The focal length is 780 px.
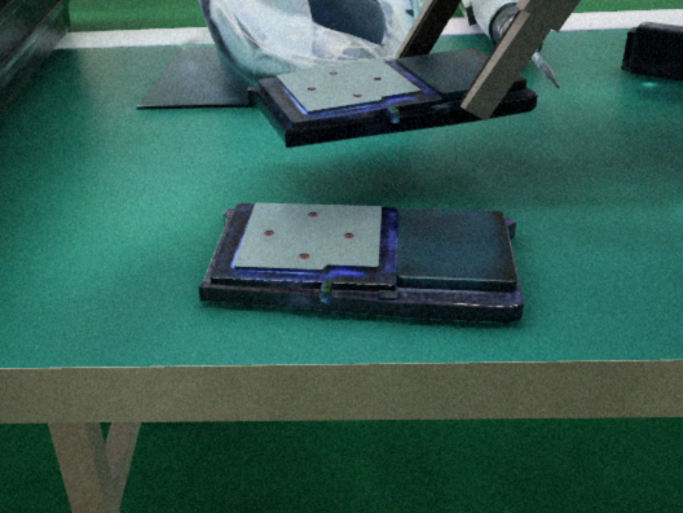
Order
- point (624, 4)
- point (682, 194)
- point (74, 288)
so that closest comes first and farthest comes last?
point (74, 288) → point (682, 194) → point (624, 4)

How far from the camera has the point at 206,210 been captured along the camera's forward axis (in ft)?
1.18

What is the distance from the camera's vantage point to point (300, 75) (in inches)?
14.71

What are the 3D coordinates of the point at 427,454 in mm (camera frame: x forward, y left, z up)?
(1266, -137, -316)

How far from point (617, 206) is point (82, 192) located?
25.3cm

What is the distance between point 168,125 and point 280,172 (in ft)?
0.31

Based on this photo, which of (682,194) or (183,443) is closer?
(682,194)

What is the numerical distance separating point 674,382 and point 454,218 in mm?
102

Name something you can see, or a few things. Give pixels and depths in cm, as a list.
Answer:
- housing [415,86]: 35.8 cm

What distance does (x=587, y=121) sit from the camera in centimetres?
44.4

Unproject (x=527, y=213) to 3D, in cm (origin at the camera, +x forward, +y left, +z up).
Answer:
(35.7, -8.3, 2.0)

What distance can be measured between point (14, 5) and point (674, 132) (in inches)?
15.40

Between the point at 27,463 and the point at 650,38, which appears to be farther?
the point at 27,463

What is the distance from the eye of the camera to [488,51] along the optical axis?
55.0 centimetres

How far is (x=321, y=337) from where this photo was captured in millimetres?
281

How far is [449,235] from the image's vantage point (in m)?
0.31

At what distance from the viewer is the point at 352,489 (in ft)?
3.95

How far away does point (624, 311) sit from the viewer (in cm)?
29.5
